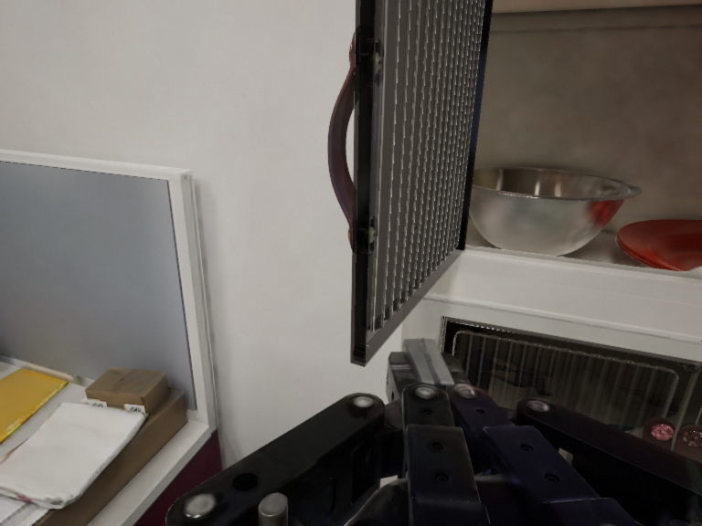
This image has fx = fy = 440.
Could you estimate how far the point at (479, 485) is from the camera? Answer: 90 mm
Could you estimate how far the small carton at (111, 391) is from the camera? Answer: 869 mm
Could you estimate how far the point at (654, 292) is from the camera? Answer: 329 mm
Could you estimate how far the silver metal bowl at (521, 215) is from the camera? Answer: 439 mm
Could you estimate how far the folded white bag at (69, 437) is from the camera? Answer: 803 mm
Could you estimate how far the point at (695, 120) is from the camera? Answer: 514 mm
